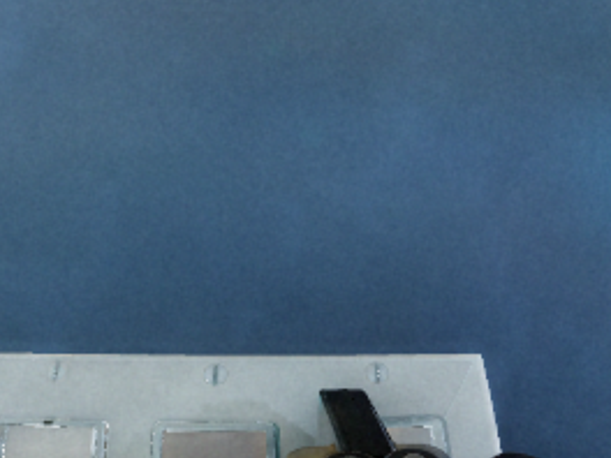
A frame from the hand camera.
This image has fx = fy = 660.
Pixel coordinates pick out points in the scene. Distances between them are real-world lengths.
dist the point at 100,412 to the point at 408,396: 8.6 centimetres
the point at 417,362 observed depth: 19.0 centimetres
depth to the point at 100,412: 16.9 centimetres
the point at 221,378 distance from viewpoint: 18.0 centimetres
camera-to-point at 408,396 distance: 18.2 centimetres
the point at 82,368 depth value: 17.8 centimetres
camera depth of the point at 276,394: 17.9 centimetres
